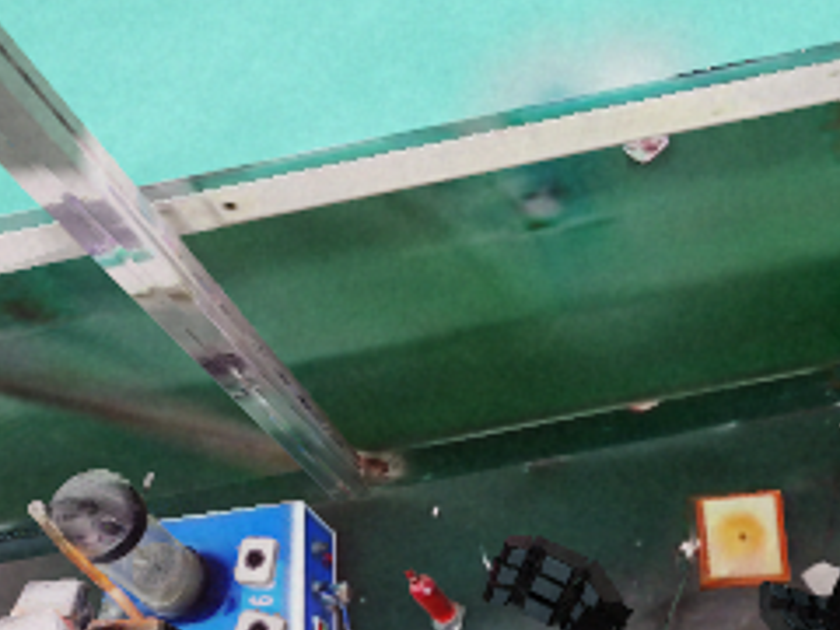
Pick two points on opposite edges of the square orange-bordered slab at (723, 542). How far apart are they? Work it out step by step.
Physical span ≈ 10.3 cm
Endpoints: (689, 547), (783, 536)
Apparent span = √((783 - 689)² + (547 - 536)²) = 95 px
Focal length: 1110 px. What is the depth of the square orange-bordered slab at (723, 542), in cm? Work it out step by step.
Depth = focal length × physical span / apparent span = 1110 × 10.3 / 95 = 120.3 cm
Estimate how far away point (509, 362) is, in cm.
135.0
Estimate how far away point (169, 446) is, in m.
1.365
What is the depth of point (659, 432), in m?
1.290
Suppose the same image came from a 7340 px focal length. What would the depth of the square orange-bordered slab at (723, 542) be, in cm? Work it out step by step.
Depth = focal length × physical span / apparent span = 7340 × 10.3 / 95 = 795.8 cm
